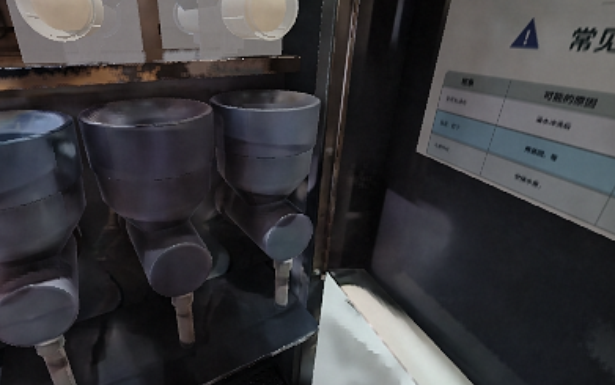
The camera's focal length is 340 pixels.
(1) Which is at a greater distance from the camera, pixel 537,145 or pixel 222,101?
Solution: pixel 222,101
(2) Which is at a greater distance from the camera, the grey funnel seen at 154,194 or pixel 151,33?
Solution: pixel 151,33
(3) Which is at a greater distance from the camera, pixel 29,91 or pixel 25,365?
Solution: pixel 25,365
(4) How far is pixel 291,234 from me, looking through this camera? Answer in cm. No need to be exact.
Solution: approx. 26 cm
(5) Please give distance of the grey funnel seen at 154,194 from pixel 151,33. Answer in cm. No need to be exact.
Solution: approx. 23 cm
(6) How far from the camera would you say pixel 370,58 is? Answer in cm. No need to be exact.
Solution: approx. 25 cm
